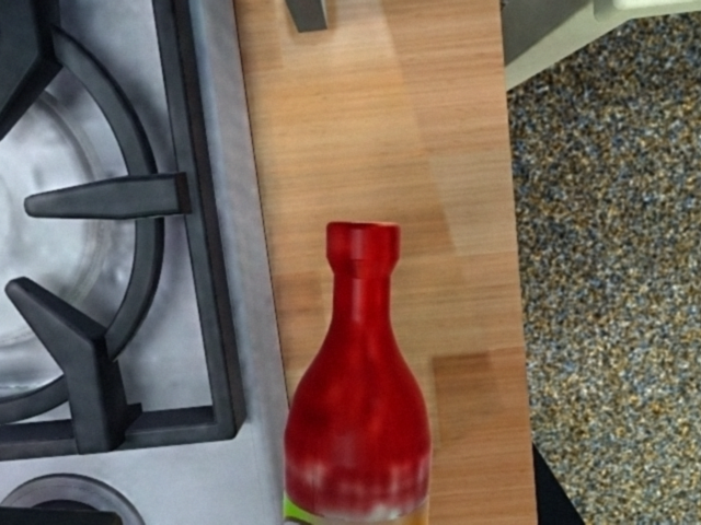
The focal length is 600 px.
Operator: What's the depth of point 209,350 in this frame? Report lengths in millimetres.
Robot: 156
Operator: What distance separates point 94,156 from point 415,479? Report lengths in millimetres.
Robot: 116
Operator: Tell me which of point 440,524 and point 144,196 is more distant from the lens.
Robot: point 440,524
Operator: What's the distance to point 94,156 from the camera position? Report lengths in millimetres.
Robot: 160
Operator: farther from camera: point 415,479 or point 413,55?
Robot: point 413,55
Operator: What's the distance to point 181,502 from the camera position? Report lengths in millimetres.
Robot: 175
